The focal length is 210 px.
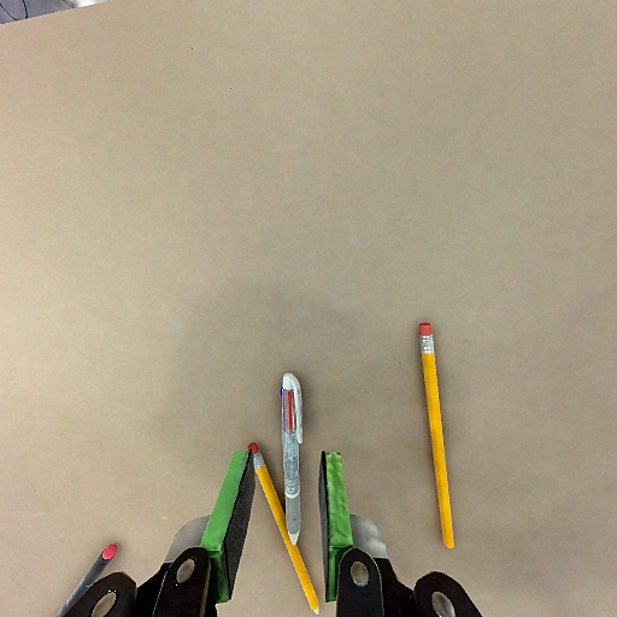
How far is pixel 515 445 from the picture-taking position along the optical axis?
15.2cm

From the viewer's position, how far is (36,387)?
0.467ft

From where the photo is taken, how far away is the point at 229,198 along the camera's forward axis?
0.12 metres

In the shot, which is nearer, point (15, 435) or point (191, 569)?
point (191, 569)

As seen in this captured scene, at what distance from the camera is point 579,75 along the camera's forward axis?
0.351 ft

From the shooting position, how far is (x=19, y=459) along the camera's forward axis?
0.15 m

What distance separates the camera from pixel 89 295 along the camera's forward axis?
130 millimetres

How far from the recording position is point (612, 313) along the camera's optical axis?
0.13 metres

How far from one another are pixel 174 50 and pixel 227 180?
0.06 meters

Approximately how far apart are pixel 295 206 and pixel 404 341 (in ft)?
0.35

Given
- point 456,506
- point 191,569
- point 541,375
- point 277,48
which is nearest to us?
point 191,569

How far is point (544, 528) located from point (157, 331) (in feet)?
1.09

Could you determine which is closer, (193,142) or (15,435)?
(193,142)

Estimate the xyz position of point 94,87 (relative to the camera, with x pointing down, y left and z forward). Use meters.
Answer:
(-0.115, 0.112, 0.108)

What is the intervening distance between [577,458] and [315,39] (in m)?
0.32

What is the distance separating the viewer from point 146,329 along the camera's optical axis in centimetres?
13.4

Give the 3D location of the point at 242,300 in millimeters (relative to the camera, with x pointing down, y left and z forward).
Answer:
(-5, 41, 130)
